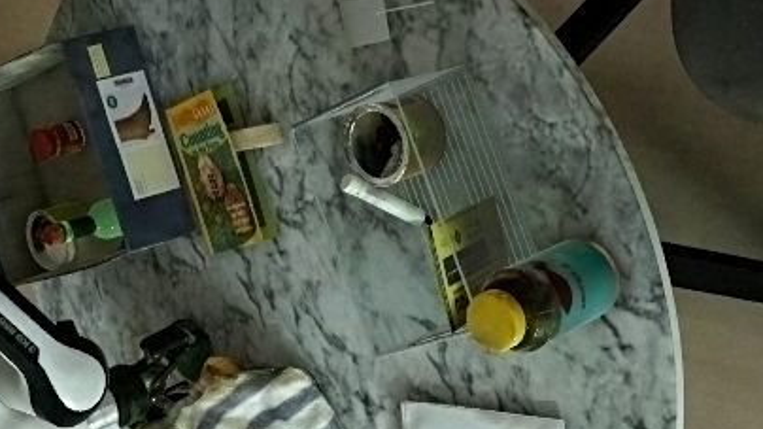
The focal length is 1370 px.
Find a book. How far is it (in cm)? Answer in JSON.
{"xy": [235, 182], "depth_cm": 163.0}
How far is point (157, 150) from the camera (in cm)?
171.1
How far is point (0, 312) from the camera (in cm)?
142.7
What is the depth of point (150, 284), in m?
1.835
